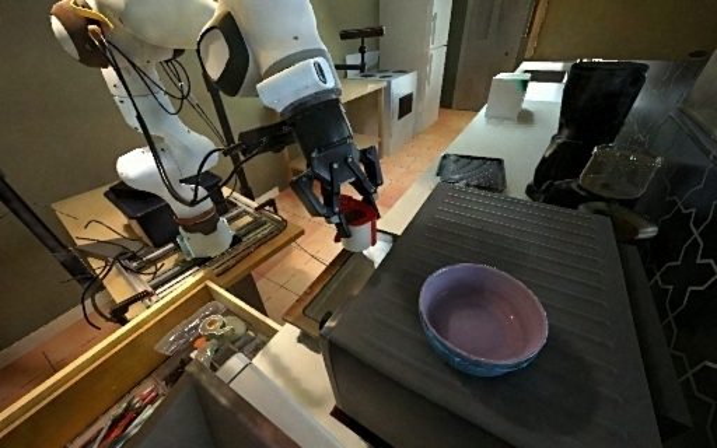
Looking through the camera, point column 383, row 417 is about 35.6 centimeters away.
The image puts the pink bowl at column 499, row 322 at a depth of 29.1 centimeters.
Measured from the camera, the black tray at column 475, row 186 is 102.8 centimeters away.
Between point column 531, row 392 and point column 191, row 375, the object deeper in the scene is point column 531, row 392.
